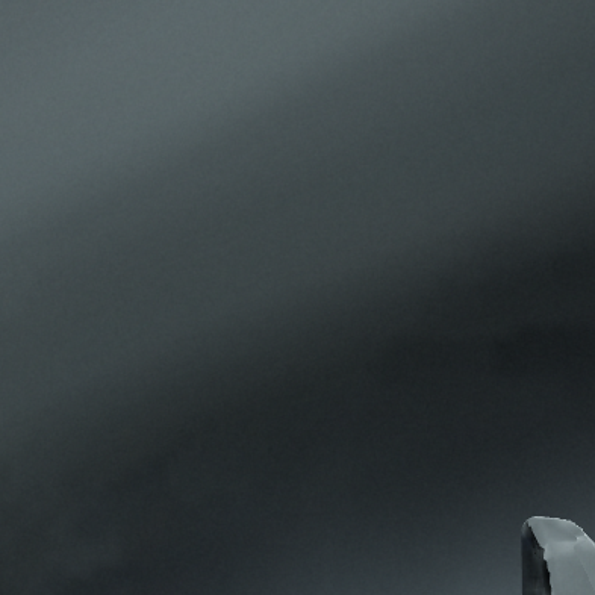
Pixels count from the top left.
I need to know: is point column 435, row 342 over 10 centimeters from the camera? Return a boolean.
True
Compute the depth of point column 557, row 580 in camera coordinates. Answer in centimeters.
9.5 centimeters
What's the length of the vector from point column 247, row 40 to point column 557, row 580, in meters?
0.149 meters
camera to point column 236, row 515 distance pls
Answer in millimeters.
217 millimeters
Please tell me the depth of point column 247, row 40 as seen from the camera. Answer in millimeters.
204 millimeters
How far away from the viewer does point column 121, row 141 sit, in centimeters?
21.2 centimeters
